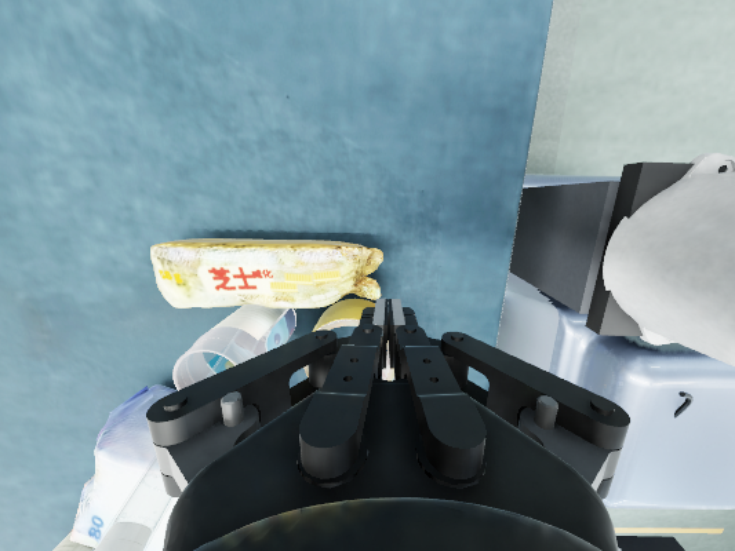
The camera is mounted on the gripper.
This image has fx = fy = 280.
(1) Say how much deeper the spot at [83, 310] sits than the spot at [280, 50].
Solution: 3.3 inches.
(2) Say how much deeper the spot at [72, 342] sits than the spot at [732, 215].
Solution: 6.6 inches.
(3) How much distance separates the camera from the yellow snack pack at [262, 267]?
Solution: 9.6 inches.
